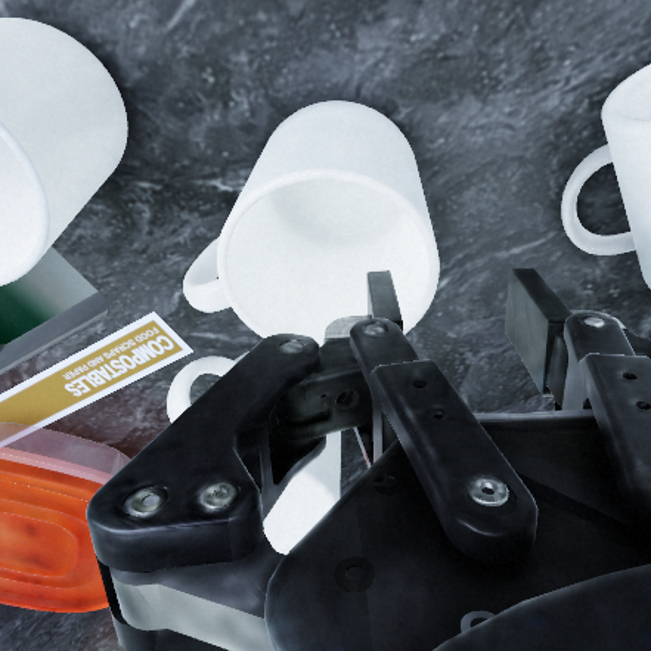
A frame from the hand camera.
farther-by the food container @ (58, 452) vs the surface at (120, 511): 29.2 cm
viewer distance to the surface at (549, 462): 8.8 cm
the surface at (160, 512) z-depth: 8.0 cm
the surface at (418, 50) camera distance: 23.0 cm
